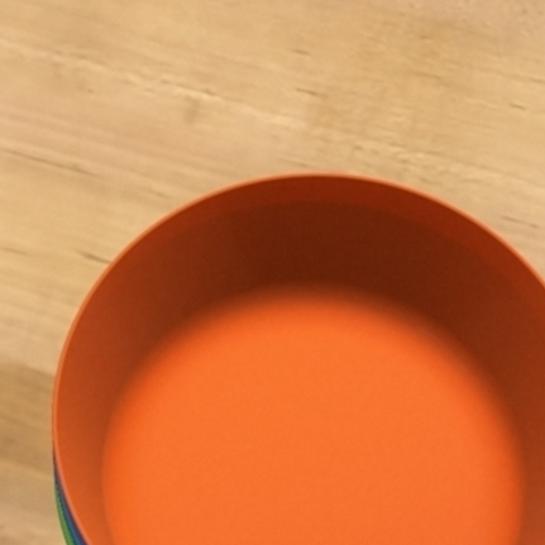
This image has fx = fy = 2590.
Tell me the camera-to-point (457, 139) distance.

68.7 cm

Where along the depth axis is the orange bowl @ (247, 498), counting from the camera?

60.0 cm

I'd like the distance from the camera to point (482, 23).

70.3 cm

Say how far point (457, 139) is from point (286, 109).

4.6 cm

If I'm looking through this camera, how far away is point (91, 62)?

69.0 cm

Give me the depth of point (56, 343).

65.4 cm

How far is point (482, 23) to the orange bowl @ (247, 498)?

17.0 cm

